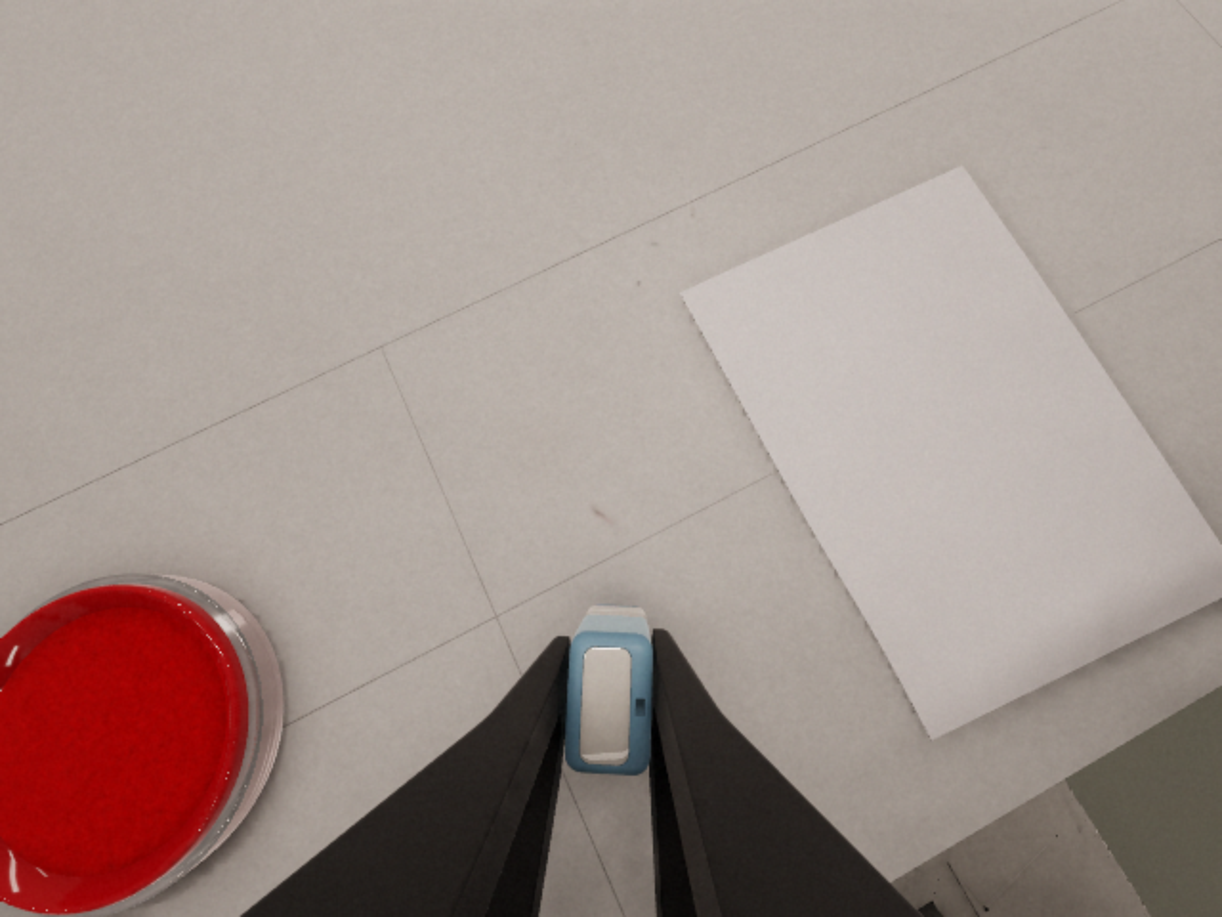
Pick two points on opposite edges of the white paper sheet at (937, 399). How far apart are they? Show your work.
Real size ≈ 14.5 cm
Edge pixels: (836, 221), (1088, 662)
Size in pixels = √((1088 − 836)² + (662 − 221)²) = 508 px
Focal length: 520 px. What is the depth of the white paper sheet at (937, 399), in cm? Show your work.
Distance from the camera = focal length × real size / size in pixels = 520 × 14.5 / 508 = 14.8 cm
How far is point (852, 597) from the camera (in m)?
0.143
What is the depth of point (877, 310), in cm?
16.1
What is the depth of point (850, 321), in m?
0.160
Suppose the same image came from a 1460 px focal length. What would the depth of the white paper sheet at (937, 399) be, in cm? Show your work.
Distance from the camera = focal length × real size / size in pixels = 1460 × 14.5 / 508 = 41.7 cm
